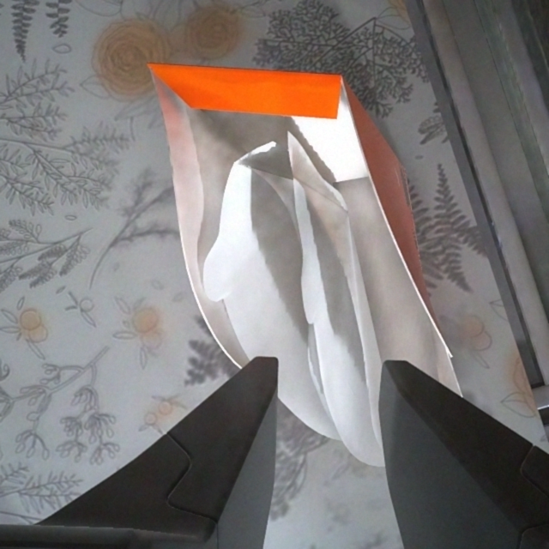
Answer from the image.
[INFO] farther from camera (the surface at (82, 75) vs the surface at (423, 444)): The surface at (82, 75).
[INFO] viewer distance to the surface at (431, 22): 304 millimetres.
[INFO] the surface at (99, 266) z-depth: 297 millimetres.
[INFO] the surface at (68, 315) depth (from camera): 298 millimetres.
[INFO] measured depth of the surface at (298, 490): 287 millimetres.
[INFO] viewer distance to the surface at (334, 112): 166 millimetres.
